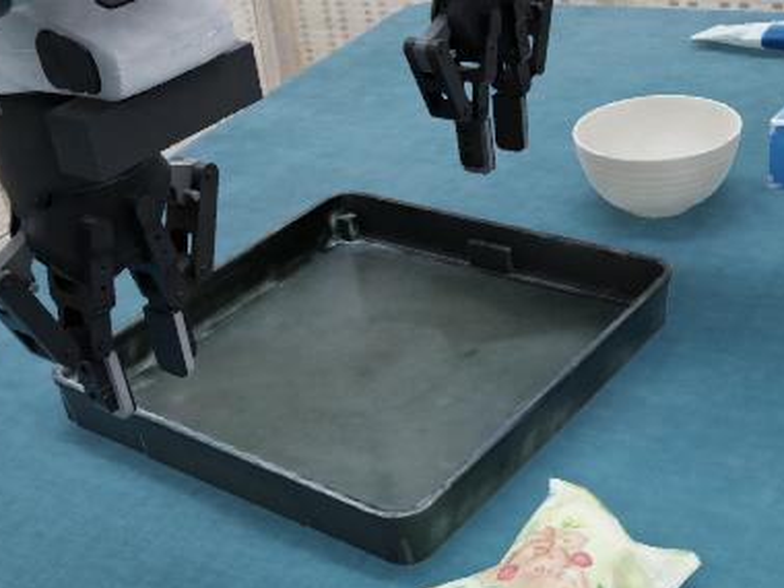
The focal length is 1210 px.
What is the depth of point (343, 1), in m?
1.599
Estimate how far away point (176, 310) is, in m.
0.600
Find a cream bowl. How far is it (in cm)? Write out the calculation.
Pixel: (622, 166)
Edges: (579, 156), (734, 156)
Size in pixels = 734 - 579 = 155 px
True size ≈ 10.6 cm
Depth = focal length · true size / size in pixels = 1210 · 10.6 / 155 = 82.7 cm
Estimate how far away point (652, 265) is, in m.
0.746
